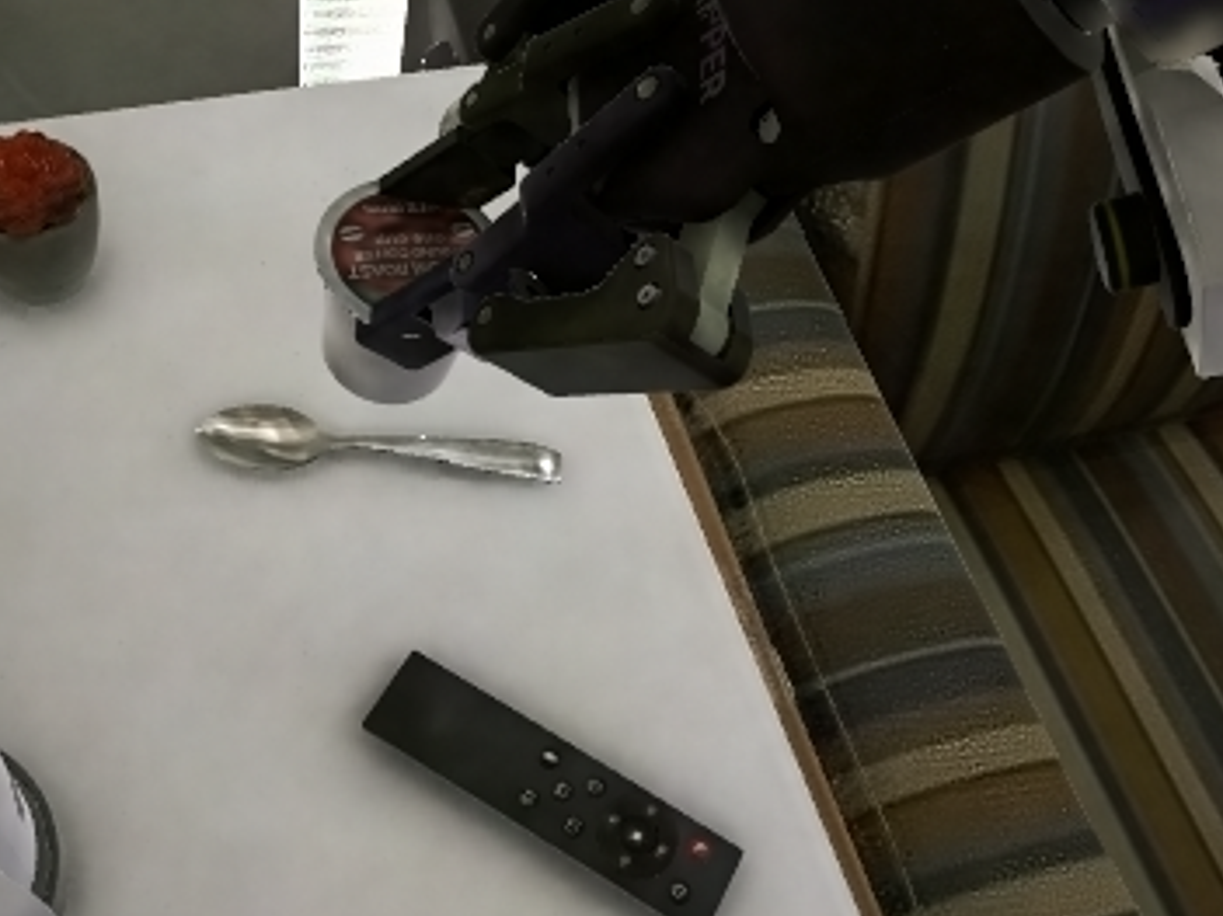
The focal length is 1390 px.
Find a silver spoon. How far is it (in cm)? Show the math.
Pixel: (280, 437)
Endpoints: (199, 433), (556, 450)
Size in the image = √((556 - 199)² + (450 - 433)²) = 357 px
Physical size ≈ 15.9 cm
Depth = focal length · physical size / size in the image = 1390 · 15.9 / 357 = 61.9 cm
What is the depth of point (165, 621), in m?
0.566
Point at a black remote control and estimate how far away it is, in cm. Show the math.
Pixel: (628, 837)
Endpoints: (387, 686), (724, 897)
Size in the image = √((724 - 387)² + (897 - 686)²) = 398 px
Physical size ≈ 15.1 cm
Depth = focal length · physical size / size in the image = 1390 · 15.1 / 398 = 52.7 cm
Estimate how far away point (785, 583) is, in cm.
67.5
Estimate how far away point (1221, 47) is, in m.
0.246
